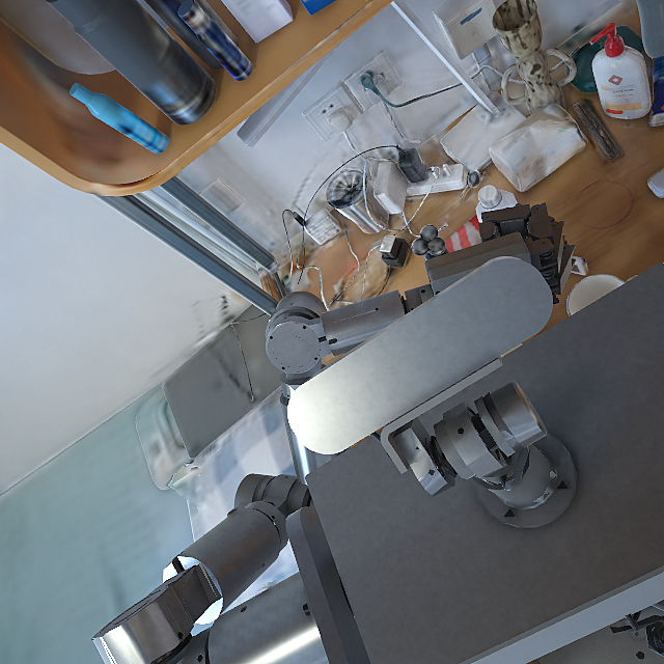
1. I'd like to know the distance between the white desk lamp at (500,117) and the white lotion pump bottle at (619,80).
22.7 cm
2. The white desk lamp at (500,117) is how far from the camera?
121.7 cm
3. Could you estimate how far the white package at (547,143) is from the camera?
111.2 cm
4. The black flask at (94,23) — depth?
70.5 cm
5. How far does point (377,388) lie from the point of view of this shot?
35.5 cm
